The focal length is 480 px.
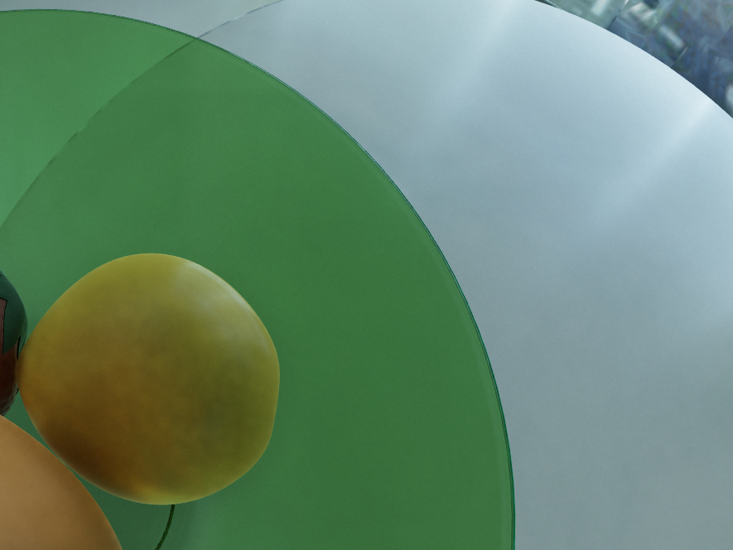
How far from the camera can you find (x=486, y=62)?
28.7 centimetres

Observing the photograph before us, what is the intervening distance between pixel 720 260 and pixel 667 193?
62mm

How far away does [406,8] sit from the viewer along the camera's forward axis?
29.4cm

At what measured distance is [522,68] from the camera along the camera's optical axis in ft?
0.990

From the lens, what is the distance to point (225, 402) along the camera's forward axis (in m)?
0.077

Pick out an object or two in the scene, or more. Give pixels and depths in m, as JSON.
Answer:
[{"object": "yellow fruit", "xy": [170, 353], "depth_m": 0.073}]

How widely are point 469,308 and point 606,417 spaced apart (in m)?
0.145

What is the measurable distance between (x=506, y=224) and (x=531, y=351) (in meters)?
0.061

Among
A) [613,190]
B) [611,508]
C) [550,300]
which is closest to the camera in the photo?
[611,508]

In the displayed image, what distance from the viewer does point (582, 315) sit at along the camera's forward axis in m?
0.195

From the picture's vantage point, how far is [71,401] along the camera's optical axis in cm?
7.1

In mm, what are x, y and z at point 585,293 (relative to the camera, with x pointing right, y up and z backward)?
(100, -10, -203)

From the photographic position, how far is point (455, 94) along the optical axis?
0.251m

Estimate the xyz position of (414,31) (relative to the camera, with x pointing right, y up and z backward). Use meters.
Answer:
(0.032, 0.155, -0.278)

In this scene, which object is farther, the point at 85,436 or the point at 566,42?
the point at 566,42

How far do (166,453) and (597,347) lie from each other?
177mm

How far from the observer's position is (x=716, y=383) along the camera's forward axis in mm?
205

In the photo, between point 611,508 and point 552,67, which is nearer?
point 611,508
